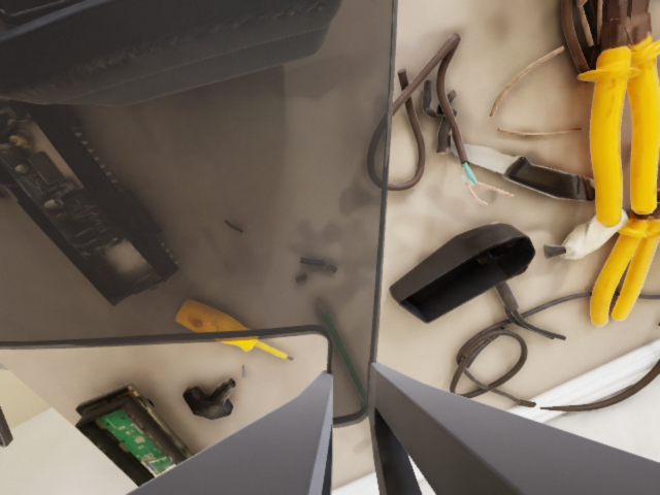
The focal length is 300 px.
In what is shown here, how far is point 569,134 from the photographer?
0.834ft

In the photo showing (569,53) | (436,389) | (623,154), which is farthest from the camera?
(623,154)

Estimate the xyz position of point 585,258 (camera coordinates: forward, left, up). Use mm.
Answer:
(298, -254, -11)

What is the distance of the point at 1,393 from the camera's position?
3.933ft

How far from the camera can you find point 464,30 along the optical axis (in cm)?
22.0

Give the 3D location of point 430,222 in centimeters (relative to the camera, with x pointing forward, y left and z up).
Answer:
(27.0, -9.1, 2.3)

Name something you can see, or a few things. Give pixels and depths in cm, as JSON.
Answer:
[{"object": "white cable trunking strip", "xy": [592, 378], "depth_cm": 34.4}, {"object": "small knife", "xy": [488, 160], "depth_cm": 24.8}, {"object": "black plastic casing", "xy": [444, 275], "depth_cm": 28.8}, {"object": "yellow pliers", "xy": [645, 239], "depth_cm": 27.7}, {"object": "black case", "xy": [144, 454], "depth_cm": 30.0}]

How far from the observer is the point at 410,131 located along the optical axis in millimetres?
242

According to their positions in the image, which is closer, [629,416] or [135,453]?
[135,453]

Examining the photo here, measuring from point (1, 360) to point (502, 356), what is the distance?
1.646ft

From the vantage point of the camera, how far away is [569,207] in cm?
27.8

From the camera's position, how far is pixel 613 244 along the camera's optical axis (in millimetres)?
296

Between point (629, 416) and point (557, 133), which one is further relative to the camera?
point (629, 416)

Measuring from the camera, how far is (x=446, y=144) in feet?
0.77

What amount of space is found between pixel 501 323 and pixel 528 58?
0.24 metres

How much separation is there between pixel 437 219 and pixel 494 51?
134 mm

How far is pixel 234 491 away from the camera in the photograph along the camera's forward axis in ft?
0.09

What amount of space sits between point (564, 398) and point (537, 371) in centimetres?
4.5
